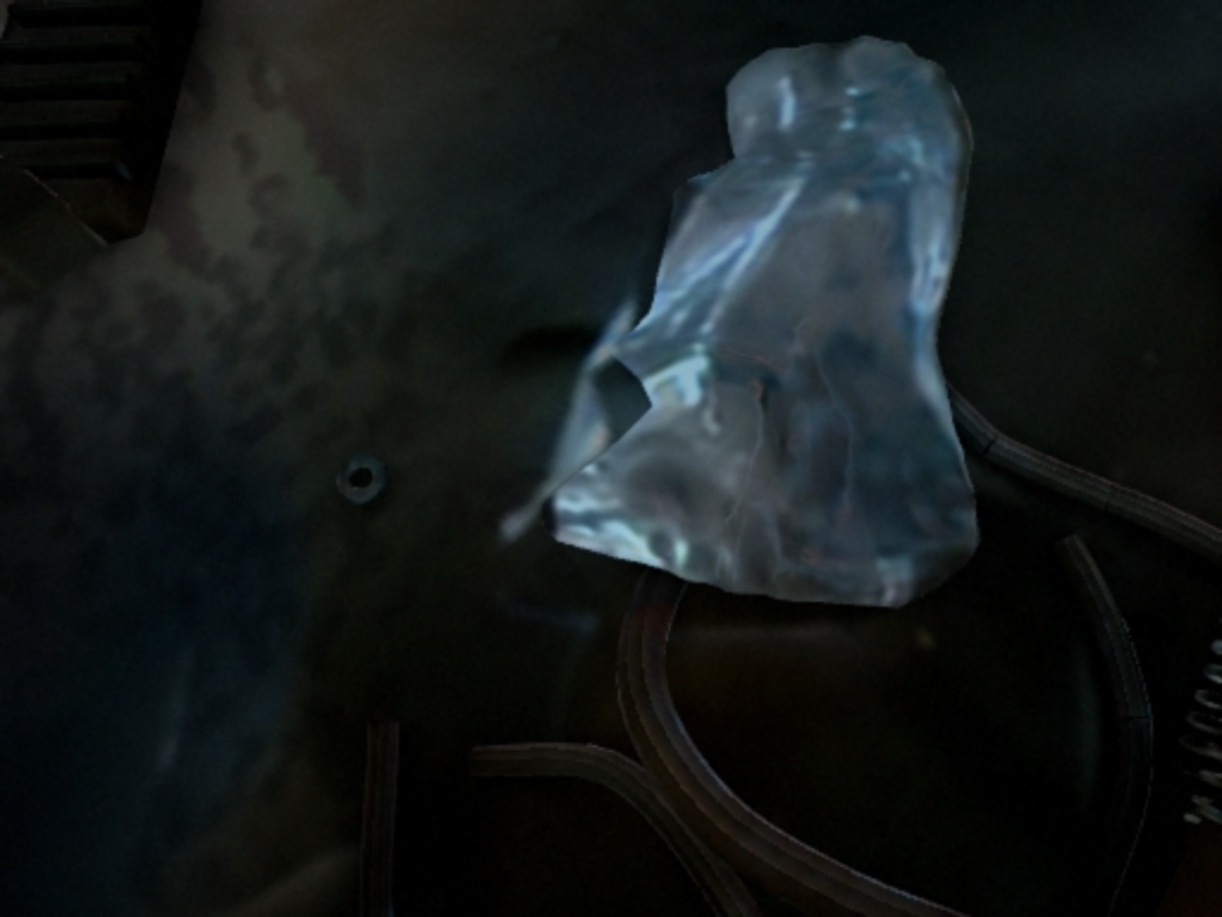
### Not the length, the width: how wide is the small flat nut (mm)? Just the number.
16

